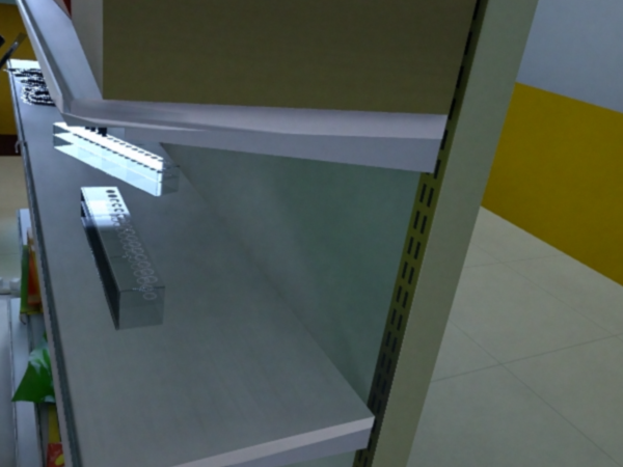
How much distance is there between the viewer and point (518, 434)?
2066 millimetres

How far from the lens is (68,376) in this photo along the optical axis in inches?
21.44

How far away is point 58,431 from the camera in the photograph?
3.765 ft

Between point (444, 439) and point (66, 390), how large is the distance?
1.721 meters

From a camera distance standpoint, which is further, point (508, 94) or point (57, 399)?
point (57, 399)

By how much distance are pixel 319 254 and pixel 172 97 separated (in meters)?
0.344

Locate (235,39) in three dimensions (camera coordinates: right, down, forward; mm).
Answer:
(-45, -114, 330)

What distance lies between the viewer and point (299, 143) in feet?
1.282

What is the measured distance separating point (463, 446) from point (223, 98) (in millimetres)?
1918

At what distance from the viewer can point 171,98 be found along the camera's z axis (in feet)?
1.076

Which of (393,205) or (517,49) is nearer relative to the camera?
(517,49)

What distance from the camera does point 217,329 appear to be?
0.651 metres

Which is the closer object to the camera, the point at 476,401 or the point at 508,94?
the point at 508,94

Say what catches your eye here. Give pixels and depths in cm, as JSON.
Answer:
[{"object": "clear display holder", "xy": [129, 169], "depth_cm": 100.4}]

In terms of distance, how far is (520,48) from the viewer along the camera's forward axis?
426 mm

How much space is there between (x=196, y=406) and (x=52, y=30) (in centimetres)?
37.5

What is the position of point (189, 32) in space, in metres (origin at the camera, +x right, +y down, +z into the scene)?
(-0.069, -0.113, 0.317)

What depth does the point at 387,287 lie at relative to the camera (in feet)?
1.733
